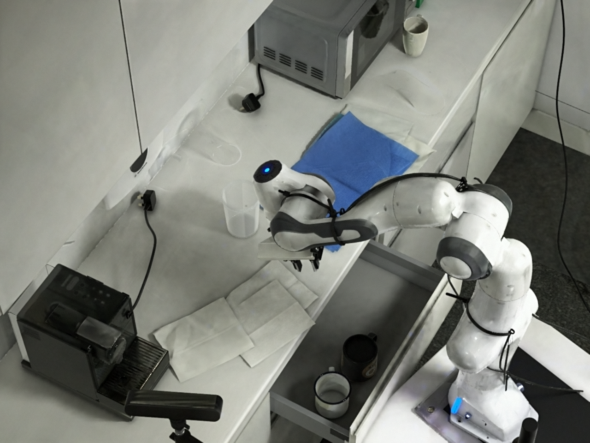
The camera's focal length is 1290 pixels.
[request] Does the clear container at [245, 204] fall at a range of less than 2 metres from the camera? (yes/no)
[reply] no
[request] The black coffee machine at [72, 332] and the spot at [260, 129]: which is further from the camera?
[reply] spot at [260, 129]
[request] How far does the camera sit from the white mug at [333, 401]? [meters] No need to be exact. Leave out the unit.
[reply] 3.2
